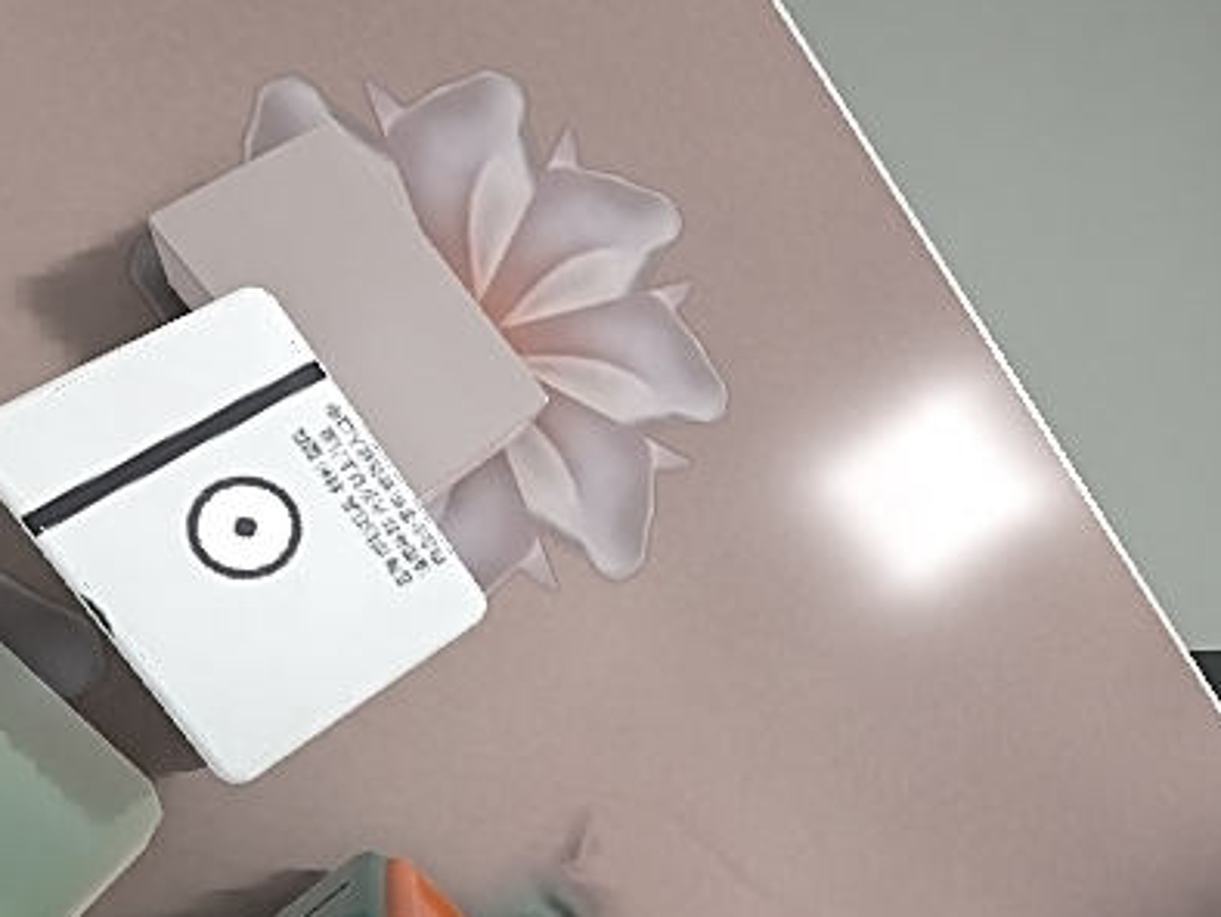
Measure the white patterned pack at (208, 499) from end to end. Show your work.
True size ~ 7.9 cm
Opposite edges: (105, 354), (356, 708)
Size in the image = sqrt((356 - 105)**2 + (708 - 354)**2) = 434 px
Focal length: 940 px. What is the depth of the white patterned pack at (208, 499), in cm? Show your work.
Depth = focal length * true size / size in the image = 940 * 7.9 / 434 = 17.1 cm
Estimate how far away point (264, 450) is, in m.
0.181
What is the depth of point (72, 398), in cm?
17.0
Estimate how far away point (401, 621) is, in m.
0.187
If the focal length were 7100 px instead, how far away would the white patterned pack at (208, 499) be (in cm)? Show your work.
Depth = focal length * true size / size in the image = 7100 * 7.9 / 434 = 129.2 cm
